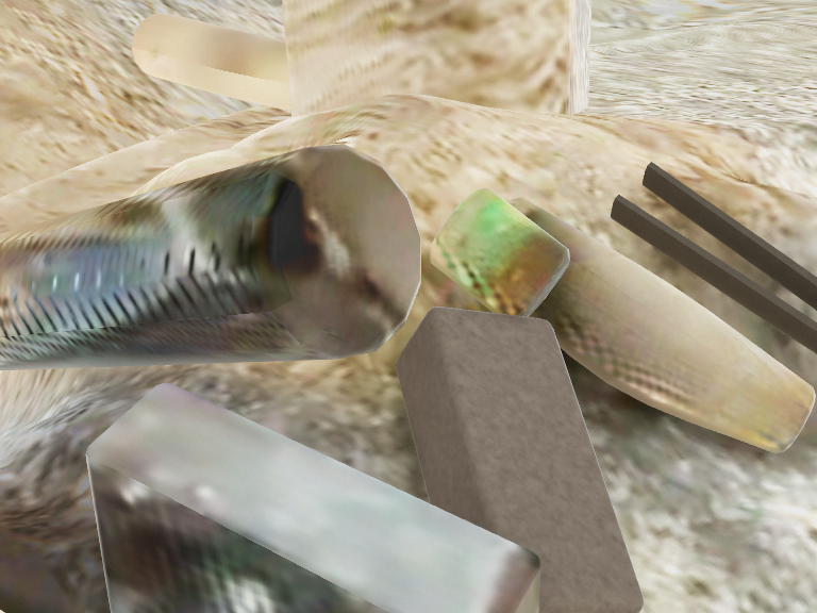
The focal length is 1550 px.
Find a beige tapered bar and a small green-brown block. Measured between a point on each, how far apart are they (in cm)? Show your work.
Beige tapered bar: pixel (623, 334), depth ≈ 46.8 cm
Small green-brown block: pixel (477, 252), depth ≈ 45.2 cm
Difference in the image plane ≈ 5.1 cm
Depth difference = 46.8 − 45.2 = 1.6 cm
Distance = √(difference in the image plane² + depth difference²) = √(5.1² + 1.6²) = 5.3 cm
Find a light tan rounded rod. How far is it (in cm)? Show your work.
Pixel: (163, 48)
Opposite edges: (208, 91), (223, 26)
Span in pixels = √((223 − 208)² + (91 − 26)²) = 67 px
Actual span ≈ 4.1 cm
Depth = focal length × actual span ÷ span in pixels = 1550 × 4.1 ÷ 67 = 94.9 cm
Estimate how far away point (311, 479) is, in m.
0.349
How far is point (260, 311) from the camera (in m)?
0.378
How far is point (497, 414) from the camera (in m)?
0.424
